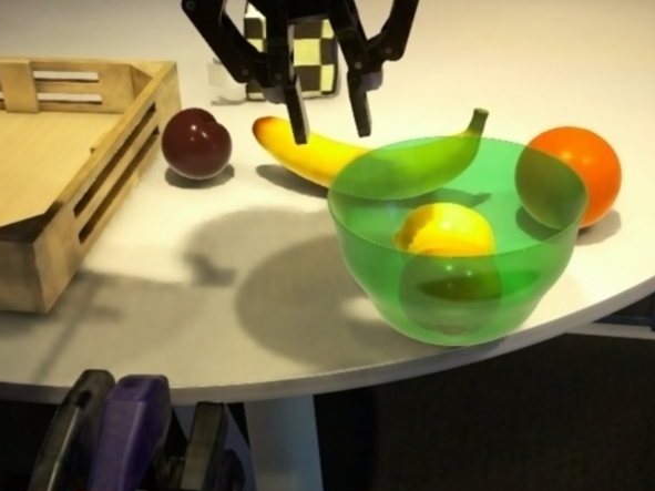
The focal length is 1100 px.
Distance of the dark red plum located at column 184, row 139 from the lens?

3 feet

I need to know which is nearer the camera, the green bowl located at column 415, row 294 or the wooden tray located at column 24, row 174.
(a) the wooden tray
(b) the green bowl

(b) the green bowl

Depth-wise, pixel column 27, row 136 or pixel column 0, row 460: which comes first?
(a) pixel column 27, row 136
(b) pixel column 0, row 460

(a) pixel column 27, row 136

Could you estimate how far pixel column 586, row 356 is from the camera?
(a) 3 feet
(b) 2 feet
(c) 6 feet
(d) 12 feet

(c) 6 feet

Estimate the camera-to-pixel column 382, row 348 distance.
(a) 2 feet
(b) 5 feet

(a) 2 feet

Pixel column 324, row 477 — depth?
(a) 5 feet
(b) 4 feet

(a) 5 feet

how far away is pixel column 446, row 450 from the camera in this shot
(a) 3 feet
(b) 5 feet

(b) 5 feet

